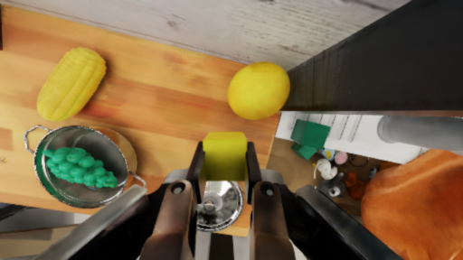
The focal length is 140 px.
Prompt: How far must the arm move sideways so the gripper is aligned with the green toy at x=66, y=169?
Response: left 175 mm

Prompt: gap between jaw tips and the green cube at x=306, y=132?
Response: approximately 108 mm

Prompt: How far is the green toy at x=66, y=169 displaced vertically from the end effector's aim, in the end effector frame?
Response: down 43 mm

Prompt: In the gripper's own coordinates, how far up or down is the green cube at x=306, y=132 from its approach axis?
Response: down 14 mm

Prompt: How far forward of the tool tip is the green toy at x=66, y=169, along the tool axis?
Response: approximately 25 mm

